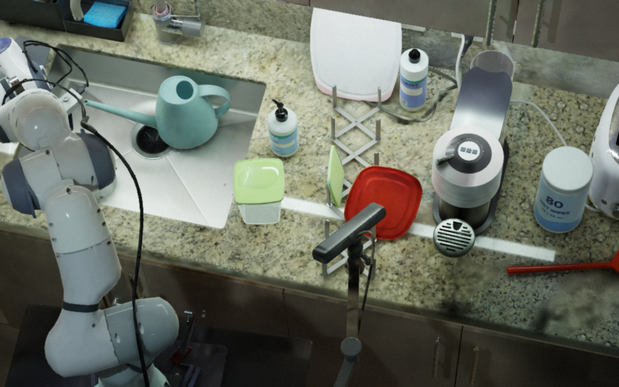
(1) What's the distance to the teal watering can located at [196, 122] from the camera position? Give it in metres.
Solution: Approx. 3.52 m.
(2) From the camera, how far is the coffee machine located at [485, 112]? Give it in metres.
Solution: Approx. 3.10 m.
(3) How far away from the viewer does the round slotted disc located at [447, 234] sit? Give it in metres.
Solution: Approx. 3.23 m.
(4) Is it more than 6 m from the camera to the spot at [326, 181]? True or false?
Solution: False.
(5) What's the camera's distance to the red utensil located at [509, 271]? Give it in metres.
Solution: Approx. 3.24 m.
(6) Q: distance between the red utensil located at [509, 271] and the coffee machine located at [485, 112]? Give it in metres.
Solution: Approx. 0.37 m.
(7) Quick one: depth of the metal dish rack located at [350, 157]? Give it in metres.
Solution: Approx. 3.38 m.
(8) How much distance separates the camera from the spot at [209, 89]? Give it in metres.
Solution: Approx. 3.50 m.
